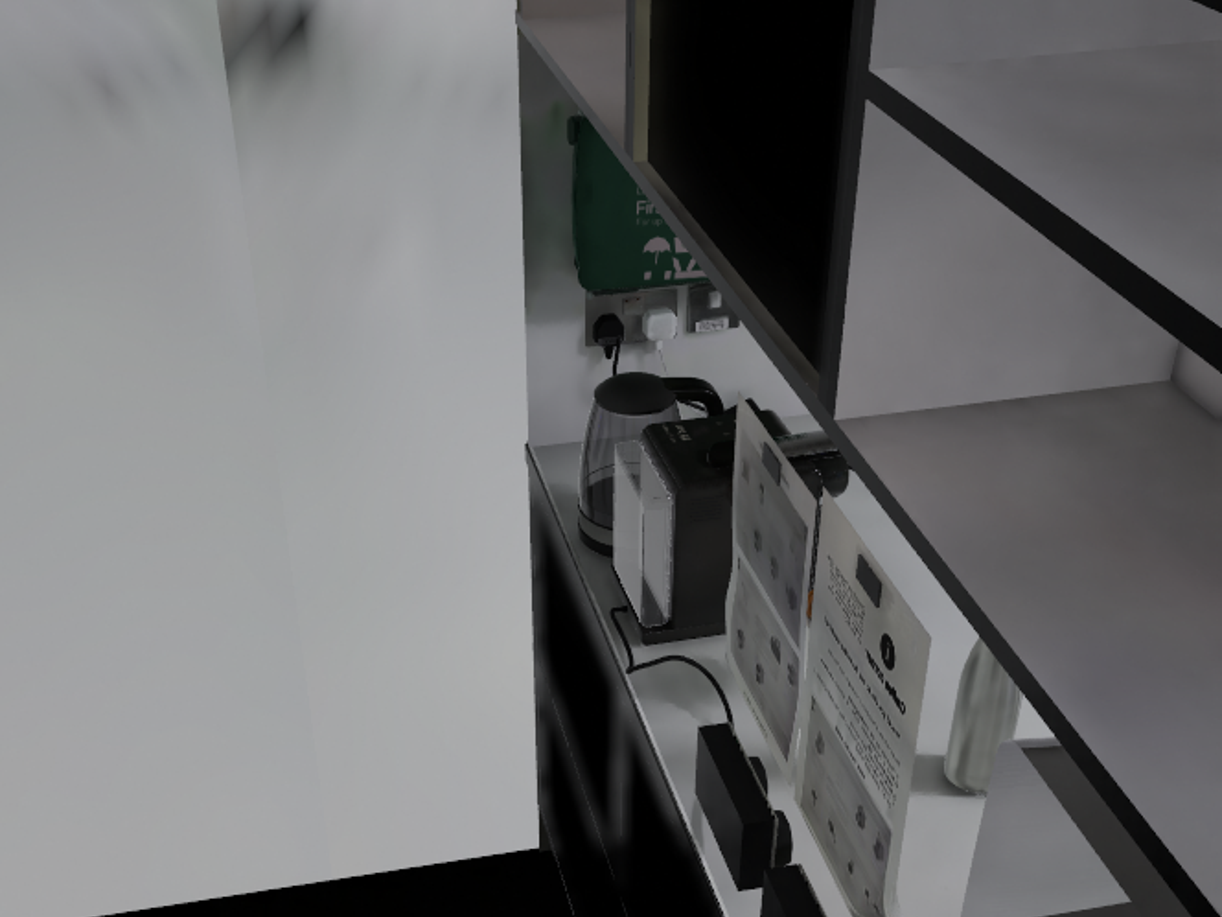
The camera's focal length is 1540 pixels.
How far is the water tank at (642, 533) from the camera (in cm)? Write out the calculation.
True size: about 24.3 cm
Endpoints: (642, 443), (642, 627)
Apparent size = 627 - 443 = 184 px
Distance = focal length * true size / apparent size = 1540 * 24.3 / 184 = 203.4 cm
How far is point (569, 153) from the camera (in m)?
2.252
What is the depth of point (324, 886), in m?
2.959
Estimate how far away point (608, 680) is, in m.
2.111
